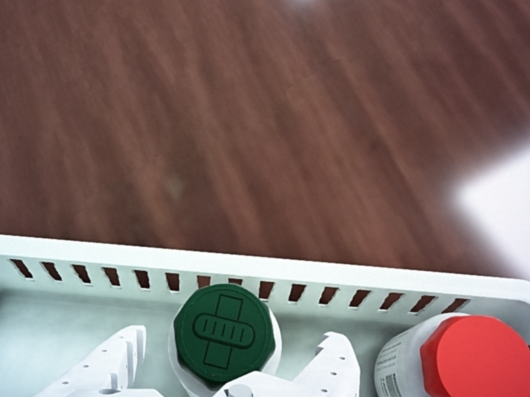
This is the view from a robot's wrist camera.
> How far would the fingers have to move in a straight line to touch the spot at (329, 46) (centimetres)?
~22.3 cm
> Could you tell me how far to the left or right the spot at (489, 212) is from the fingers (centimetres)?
15.3 cm right
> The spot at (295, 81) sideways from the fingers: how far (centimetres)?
5.6 cm right
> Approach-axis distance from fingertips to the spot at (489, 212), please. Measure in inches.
~5.1 in
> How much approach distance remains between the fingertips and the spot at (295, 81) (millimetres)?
~176 mm
